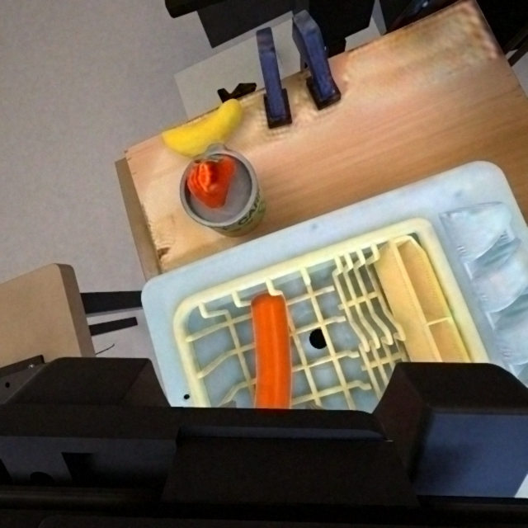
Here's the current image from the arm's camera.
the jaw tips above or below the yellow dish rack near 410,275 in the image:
below
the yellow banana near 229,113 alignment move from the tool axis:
4.2 cm left; 16.3 cm up
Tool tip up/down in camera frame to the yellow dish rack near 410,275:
up
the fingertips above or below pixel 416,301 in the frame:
below
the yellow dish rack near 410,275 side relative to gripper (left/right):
right
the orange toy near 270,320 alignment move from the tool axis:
0.1 cm left; 1.3 cm up
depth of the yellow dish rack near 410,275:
18.9 cm
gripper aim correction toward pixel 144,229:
14.4 cm left; 4.6 cm up
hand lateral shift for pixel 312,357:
3.5 cm right
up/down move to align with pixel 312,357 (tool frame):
3.3 cm down
